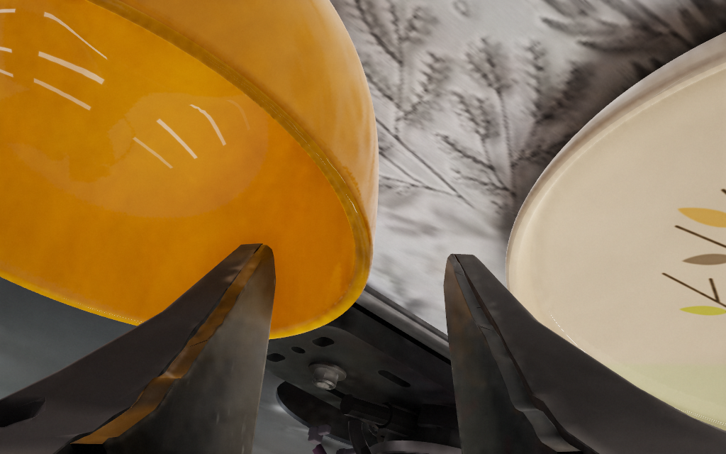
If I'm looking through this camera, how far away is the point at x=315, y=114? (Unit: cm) 11.6 centimetres
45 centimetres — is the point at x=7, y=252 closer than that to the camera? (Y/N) Y
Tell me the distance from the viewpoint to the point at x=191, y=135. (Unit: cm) 19.6 centimetres
